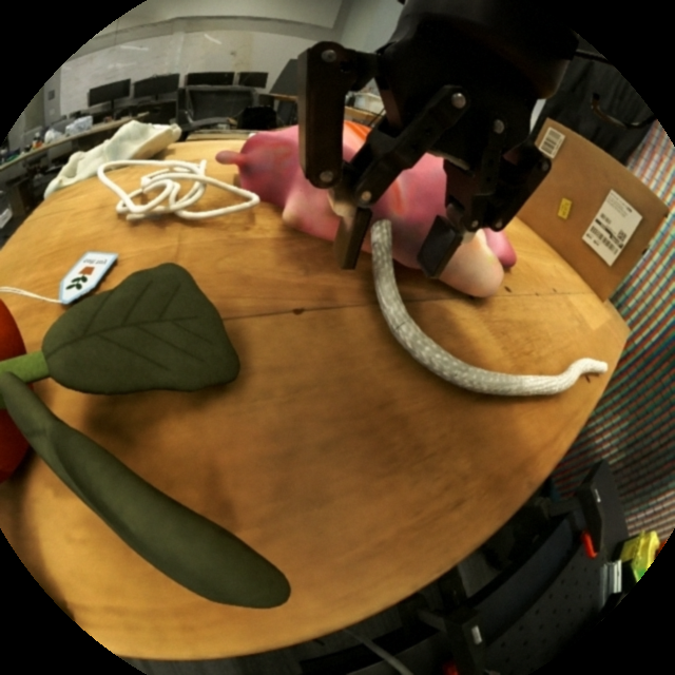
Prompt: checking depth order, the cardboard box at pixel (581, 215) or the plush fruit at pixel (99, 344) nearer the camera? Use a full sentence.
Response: Of the cardboard box at pixel (581, 215) and the plush fruit at pixel (99, 344), the lower depth value goes to the plush fruit.

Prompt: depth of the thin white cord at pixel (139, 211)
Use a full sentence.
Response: From the viewpoint of this photo, the thin white cord at pixel (139, 211) is 13.7 cm away.

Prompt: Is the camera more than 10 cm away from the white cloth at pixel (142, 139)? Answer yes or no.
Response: Yes

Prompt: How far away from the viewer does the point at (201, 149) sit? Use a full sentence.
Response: From the viewpoint of this photo, the point at (201, 149) is 30.8 cm away.

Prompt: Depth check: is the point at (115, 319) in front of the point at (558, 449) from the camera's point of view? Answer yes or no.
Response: Yes

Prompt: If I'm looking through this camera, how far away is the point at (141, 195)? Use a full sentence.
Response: From where the picture was taken, the point at (141, 195) is about 18.7 cm away.

